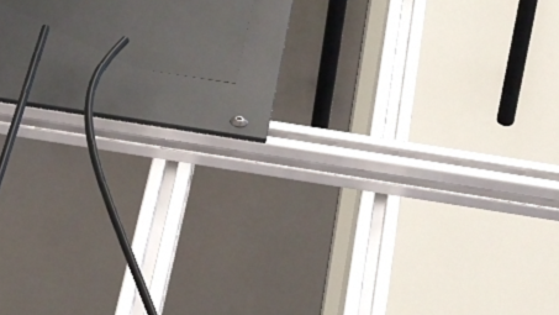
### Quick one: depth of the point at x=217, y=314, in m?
2.10

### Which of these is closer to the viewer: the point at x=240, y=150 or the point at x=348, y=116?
point at x=240, y=150

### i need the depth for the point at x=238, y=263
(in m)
2.07

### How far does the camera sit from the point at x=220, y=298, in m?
2.09

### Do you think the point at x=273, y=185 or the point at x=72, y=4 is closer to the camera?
point at x=72, y=4

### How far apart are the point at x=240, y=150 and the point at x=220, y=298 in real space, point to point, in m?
0.62

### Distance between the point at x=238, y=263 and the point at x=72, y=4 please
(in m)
0.55

